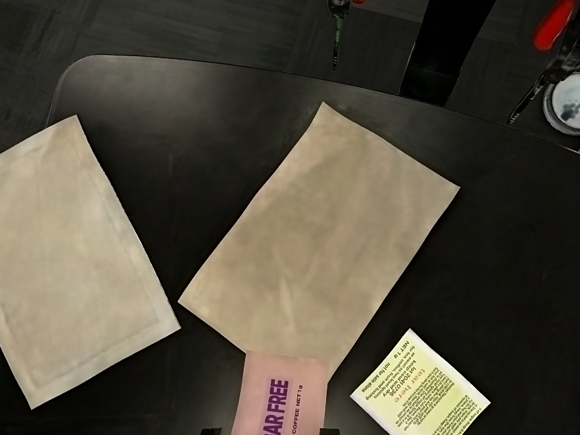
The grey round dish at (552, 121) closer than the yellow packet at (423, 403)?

no

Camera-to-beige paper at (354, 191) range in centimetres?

~31.5 cm

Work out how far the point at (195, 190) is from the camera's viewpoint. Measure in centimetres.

~32.6 cm

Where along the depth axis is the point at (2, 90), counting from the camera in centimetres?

~148.3 cm

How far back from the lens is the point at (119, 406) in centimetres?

~30.4 cm

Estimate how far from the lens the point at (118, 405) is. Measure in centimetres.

~30.4 cm

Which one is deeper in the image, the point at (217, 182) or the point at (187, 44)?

the point at (187, 44)

